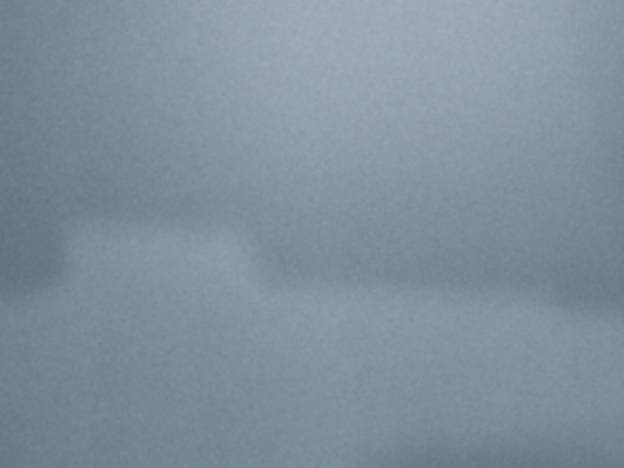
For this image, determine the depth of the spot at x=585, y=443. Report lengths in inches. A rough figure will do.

Depth: 7 inches.

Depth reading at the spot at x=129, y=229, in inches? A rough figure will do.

Roughly 7 inches.

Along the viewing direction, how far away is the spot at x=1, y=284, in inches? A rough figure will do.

The depth is 8 inches.

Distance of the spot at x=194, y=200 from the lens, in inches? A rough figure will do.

7 inches, roughly.

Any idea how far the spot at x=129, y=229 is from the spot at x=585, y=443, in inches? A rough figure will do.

Somewhere around 4 inches.

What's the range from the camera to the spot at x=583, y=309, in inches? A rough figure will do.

It's about 7 inches away.

